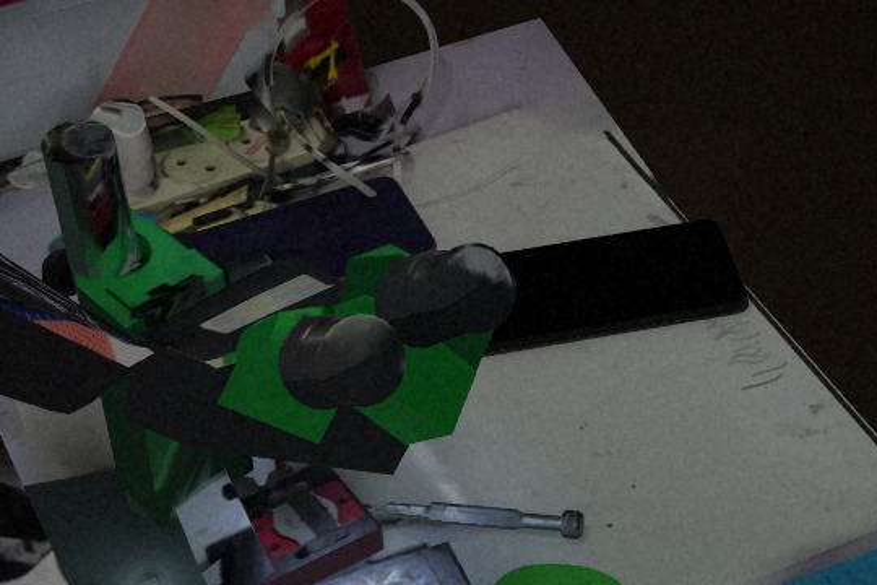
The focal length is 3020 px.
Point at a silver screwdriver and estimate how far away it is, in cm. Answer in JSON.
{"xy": [544, 522], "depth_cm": 158.6}
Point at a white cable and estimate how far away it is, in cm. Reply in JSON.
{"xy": [434, 39], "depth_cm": 180.6}
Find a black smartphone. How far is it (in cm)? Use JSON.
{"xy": [611, 293], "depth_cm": 171.4}
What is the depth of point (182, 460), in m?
1.534
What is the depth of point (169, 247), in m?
1.499
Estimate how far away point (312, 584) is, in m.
1.570
